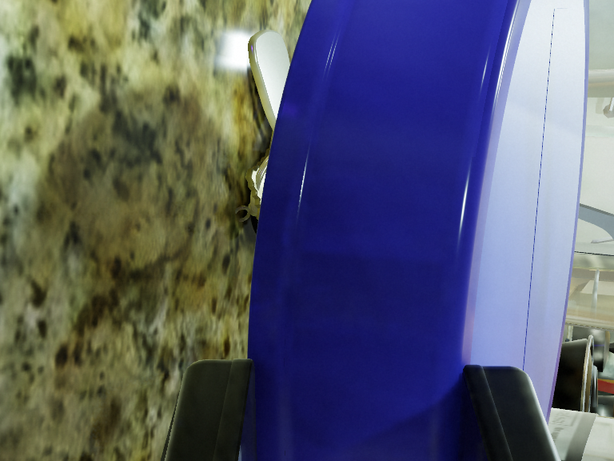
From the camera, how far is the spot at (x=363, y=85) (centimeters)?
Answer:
10.3cm.
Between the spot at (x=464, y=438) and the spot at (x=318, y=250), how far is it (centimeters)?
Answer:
2.5cm.
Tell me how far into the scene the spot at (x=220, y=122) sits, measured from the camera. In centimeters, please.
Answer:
28.7cm.
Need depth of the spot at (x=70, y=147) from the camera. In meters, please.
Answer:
0.217m.
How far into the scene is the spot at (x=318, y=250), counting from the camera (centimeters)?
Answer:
10.1cm.
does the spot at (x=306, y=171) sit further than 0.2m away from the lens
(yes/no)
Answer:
No.
